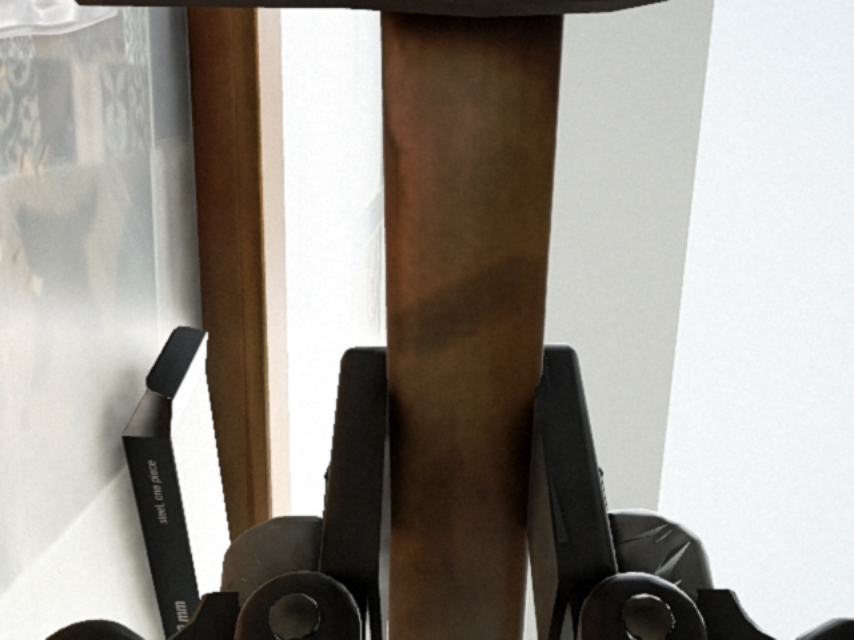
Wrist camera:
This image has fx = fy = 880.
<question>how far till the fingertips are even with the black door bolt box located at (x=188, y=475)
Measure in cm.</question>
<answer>14.0 cm</answer>
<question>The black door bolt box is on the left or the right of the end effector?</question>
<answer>left</answer>
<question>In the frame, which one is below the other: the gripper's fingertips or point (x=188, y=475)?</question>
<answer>point (x=188, y=475)</answer>
